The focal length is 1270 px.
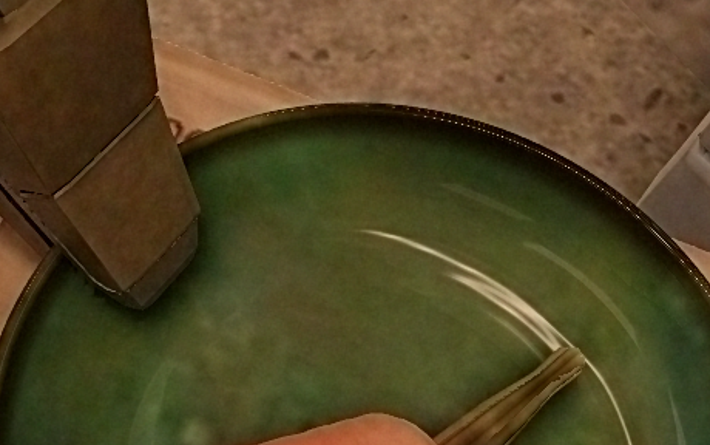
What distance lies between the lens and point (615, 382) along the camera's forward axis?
358mm

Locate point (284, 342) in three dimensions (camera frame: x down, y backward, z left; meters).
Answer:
(0.033, -0.353, 0.020)

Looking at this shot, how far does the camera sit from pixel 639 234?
356mm

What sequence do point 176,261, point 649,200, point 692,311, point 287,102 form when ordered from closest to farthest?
1. point 176,261
2. point 692,311
3. point 287,102
4. point 649,200

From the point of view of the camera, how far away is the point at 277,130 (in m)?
0.351

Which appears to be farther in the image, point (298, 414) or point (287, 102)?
point (287, 102)

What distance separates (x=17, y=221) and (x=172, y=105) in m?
0.094

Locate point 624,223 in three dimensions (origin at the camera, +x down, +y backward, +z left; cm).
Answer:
(0.0, -35.8, -7.4)

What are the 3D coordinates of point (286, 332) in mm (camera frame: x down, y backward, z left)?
(31, -354, 19)

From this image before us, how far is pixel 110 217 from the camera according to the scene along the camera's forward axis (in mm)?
304

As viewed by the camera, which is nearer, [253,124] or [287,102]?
[253,124]

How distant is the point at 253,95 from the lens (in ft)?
1.360

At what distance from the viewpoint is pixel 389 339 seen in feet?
1.179

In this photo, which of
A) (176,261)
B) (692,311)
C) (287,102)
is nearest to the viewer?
(176,261)

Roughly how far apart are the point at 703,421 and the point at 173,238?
14.9 cm

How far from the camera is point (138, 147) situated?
30.6 centimetres

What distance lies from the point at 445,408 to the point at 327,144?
3.16 inches

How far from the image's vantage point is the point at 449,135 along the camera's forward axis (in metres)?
0.361

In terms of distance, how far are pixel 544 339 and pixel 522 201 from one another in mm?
39

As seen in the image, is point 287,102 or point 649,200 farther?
point 649,200

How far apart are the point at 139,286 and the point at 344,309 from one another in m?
0.067

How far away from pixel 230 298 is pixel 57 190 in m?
0.076

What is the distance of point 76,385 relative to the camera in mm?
323
